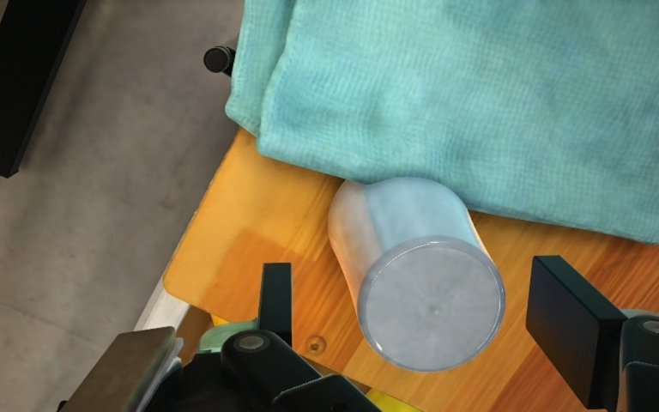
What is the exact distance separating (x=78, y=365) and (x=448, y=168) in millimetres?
811

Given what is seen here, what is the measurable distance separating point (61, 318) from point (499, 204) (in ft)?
2.58

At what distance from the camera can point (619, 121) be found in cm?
20.1

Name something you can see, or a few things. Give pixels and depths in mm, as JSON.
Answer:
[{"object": "translucent cup", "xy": [393, 227], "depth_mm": 171}]

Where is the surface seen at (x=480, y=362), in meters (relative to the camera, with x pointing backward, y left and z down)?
(-0.246, -0.058, 0.060)

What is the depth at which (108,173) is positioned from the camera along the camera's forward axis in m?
0.80

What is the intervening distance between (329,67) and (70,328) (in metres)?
0.78

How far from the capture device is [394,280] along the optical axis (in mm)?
161

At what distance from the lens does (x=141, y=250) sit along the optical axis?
0.83 meters

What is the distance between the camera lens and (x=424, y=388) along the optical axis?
0.815 feet

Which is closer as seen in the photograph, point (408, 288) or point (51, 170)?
point (408, 288)

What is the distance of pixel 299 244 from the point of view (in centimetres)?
22.8

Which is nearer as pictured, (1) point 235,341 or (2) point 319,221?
(1) point 235,341

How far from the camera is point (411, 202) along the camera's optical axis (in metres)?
0.18

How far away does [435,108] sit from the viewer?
8.06 inches

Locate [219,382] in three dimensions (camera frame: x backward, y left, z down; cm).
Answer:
(-11.5, 2.0, 3.2)

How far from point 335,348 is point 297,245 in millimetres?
45
